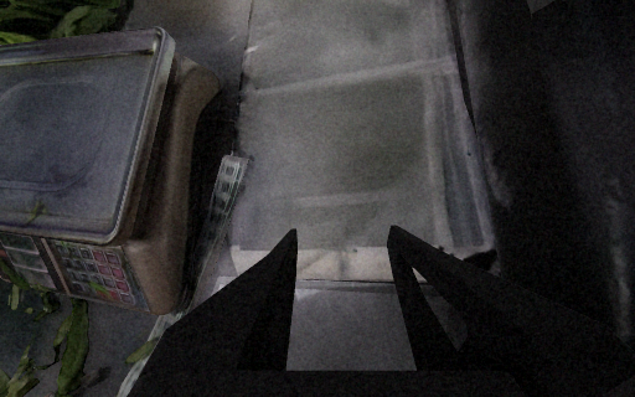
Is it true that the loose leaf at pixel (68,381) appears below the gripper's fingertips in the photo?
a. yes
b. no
a
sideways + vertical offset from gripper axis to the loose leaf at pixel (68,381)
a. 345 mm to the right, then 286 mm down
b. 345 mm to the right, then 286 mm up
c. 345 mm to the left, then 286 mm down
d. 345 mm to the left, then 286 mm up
c
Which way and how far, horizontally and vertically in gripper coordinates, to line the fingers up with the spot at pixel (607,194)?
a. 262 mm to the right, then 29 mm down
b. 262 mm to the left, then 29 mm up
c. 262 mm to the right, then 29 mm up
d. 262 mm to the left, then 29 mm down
a
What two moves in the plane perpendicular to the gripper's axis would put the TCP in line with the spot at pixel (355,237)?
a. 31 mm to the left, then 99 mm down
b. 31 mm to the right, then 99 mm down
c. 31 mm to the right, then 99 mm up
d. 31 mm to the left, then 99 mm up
b
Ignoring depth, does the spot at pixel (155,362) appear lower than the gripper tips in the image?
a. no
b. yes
b
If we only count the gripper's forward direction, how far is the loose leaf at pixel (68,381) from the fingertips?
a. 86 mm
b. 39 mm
b
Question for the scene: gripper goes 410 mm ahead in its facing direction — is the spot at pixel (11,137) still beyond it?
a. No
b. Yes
a
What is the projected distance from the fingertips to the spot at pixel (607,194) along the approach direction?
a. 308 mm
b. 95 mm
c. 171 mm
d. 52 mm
b
